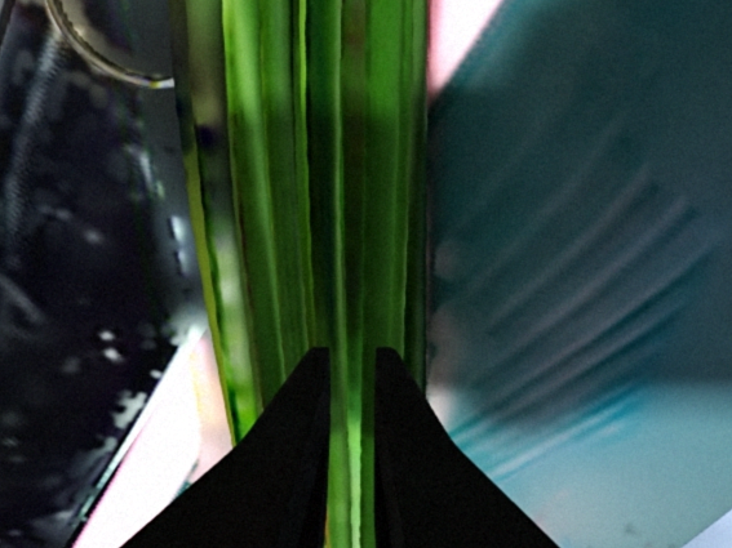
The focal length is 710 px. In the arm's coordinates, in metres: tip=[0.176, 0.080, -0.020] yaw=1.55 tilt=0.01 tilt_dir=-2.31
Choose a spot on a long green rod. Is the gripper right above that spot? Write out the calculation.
Long green rod: pixel (381, 254)
Spot straight below the gripper: (355, 291)
Error right in the picture ≈ 0.005 m
Error up in the picture ≈ 0.012 m
Picture right, in the arm's axes = (cos(yaw), sin(yaw)) = (cos(1.55), sin(1.55)) = (0.021, 1.000)
Picture up, in the arm's axes = (-sin(yaw), cos(yaw)) = (-1.000, 0.021)
Move = error right × picture right + error up × picture up = 0.005 × (0.021, 1.000) + 0.012 × (-1.000, 0.021) = (-0.012, 0.005) m
Goal = tip + move = (0.176, 0.080) + (-0.012, 0.005) = (0.164, 0.085) m
Distance to move = √((-0.012)² + 0.005²) = 0.013 m
Lined up (within 0.02 m)? 0.013 < 0.02, so yes
